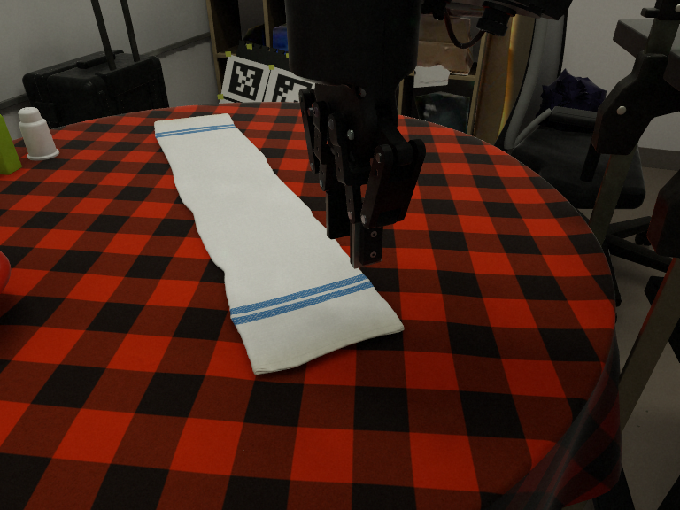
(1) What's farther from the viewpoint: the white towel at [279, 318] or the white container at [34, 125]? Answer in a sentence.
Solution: The white container, it's more distant.
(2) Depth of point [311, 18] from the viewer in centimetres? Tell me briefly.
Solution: 24.8 cm from the camera.
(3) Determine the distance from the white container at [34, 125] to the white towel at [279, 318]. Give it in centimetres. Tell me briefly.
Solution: About 54.8 cm.
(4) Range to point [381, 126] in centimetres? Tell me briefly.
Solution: Estimated at 26.7 cm.
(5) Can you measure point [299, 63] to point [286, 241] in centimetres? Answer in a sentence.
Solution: My estimate is 29.8 cm.
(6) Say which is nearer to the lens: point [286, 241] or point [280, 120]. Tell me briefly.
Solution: Point [286, 241].
